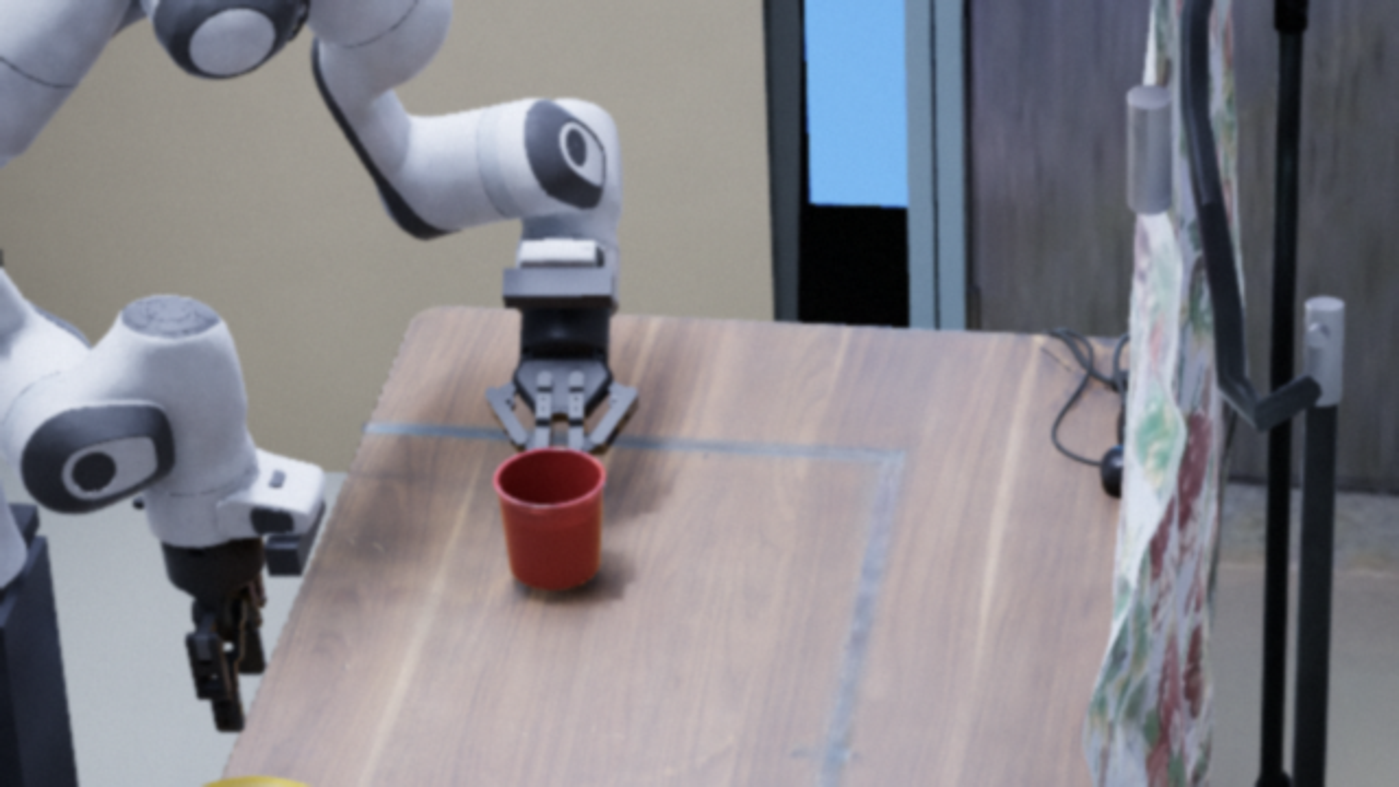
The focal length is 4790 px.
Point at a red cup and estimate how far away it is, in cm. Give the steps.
Pixel: (571, 506)
Endpoints: (549, 448), (549, 589)
Size in pixels = 589 - 448 = 141 px
Real size ≈ 11.8 cm
Distance from the camera = focal length * real size / size in pixels = 4790 * 11.8 / 141 = 400.9 cm
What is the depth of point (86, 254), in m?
5.66
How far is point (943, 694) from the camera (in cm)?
377.2
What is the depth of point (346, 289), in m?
5.63
